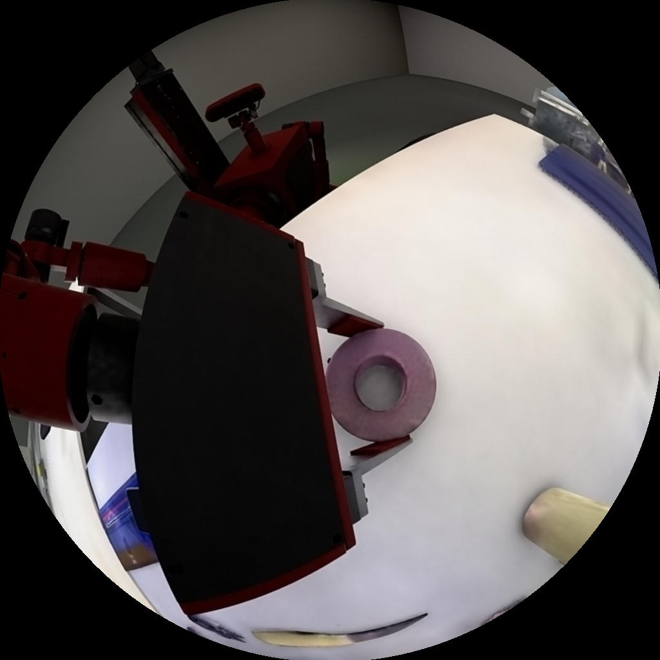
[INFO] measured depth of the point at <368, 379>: 20 centimetres
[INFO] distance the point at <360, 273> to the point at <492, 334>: 15 centimetres
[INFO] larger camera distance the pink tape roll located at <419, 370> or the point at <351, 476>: The pink tape roll located at <419, 370>
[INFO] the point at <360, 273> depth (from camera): 24 centimetres
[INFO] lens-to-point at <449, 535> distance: 12 centimetres
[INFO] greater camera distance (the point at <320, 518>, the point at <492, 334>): The point at <492, 334>
